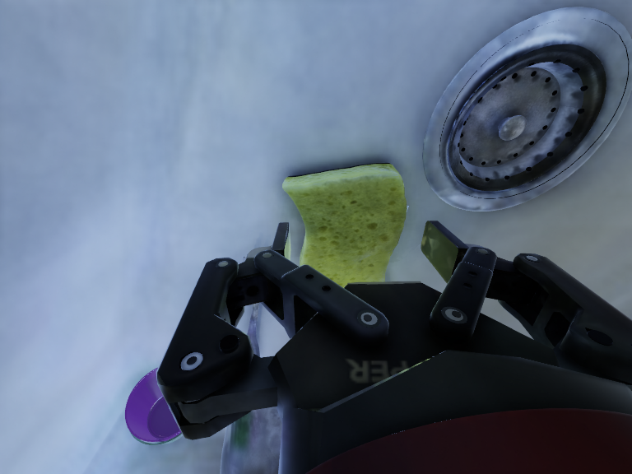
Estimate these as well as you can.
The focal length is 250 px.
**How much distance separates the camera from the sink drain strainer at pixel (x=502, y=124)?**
about 15.9 centimetres

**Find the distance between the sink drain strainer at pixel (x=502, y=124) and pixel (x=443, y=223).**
about 7.3 centimetres

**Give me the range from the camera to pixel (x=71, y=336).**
about 15.6 centimetres

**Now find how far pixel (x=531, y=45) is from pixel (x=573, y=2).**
about 2.2 centimetres

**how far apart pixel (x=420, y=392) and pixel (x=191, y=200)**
about 18.2 centimetres

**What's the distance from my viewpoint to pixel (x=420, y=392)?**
about 4.0 centimetres

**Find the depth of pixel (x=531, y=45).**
about 12.9 centimetres

